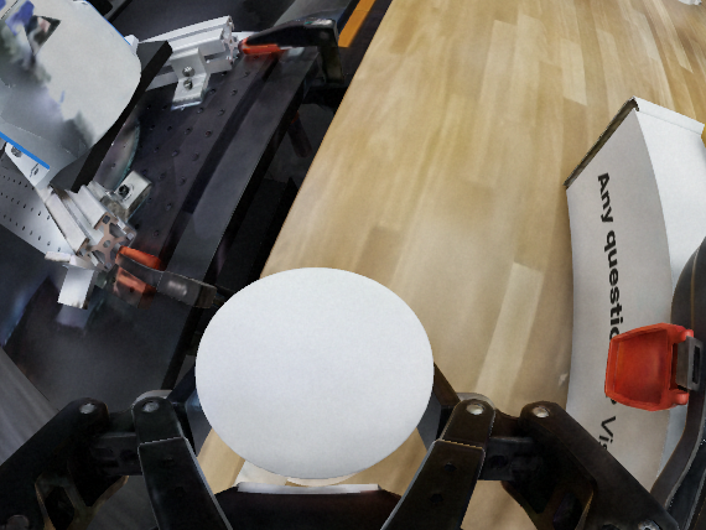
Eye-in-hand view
- the white mug at (313, 417) depth (from camera) (metres): 0.089
- the point at (652, 185) z distance from camera (metres): 0.134
- the point at (14, 245) distance to camera (metres): 0.298
- lens-to-point at (341, 193) distance (metres): 0.268
- camera depth of the point at (14, 276) (metres): 0.284
- the point at (678, 243) vs the point at (20, 92) nearer: point at (678, 243)
- camera-to-point at (291, 249) distance (metres): 0.260
